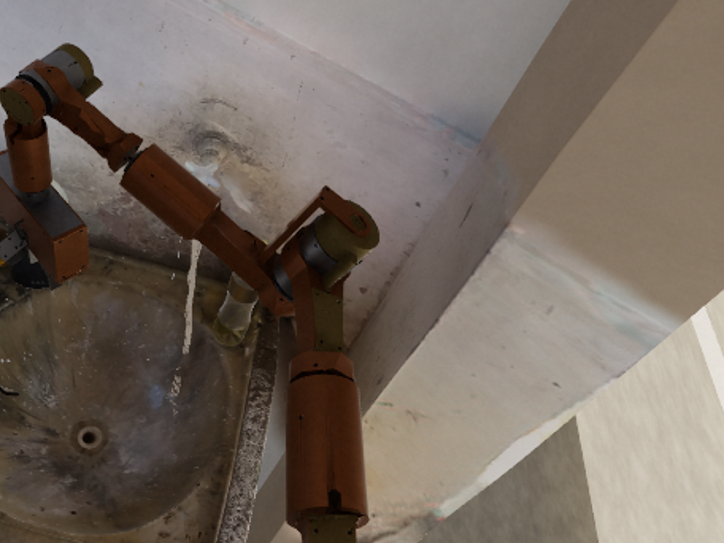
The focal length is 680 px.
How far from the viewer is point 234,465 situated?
1044 millimetres

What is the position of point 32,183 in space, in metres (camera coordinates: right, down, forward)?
(-0.365, -0.098, 0.714)

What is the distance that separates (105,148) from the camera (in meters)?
0.693

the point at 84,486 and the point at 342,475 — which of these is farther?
the point at 84,486

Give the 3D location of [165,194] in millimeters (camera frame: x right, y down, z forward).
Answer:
(-203, -79, 681)

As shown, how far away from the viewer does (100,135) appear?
0.675 m

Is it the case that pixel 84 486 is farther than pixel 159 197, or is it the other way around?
pixel 84 486

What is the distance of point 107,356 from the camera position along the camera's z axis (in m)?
1.207

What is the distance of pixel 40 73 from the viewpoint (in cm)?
64.9

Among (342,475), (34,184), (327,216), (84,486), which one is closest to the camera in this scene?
(342,475)

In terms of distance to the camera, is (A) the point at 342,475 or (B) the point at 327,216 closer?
(A) the point at 342,475

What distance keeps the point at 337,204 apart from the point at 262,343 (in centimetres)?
57.8

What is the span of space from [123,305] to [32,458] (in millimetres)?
295

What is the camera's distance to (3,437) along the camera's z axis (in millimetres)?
1054

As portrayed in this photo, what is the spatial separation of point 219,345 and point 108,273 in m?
0.240

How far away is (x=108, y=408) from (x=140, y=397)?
0.059 meters

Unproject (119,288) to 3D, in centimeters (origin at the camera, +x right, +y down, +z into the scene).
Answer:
(-43.5, 3.0, 118.0)

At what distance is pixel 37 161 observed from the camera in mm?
693

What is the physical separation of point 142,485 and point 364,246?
681 millimetres

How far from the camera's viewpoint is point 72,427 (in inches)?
45.28

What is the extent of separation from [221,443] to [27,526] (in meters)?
0.301

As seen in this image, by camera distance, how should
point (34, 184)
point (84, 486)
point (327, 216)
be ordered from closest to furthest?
point (327, 216) < point (34, 184) < point (84, 486)

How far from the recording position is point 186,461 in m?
1.103
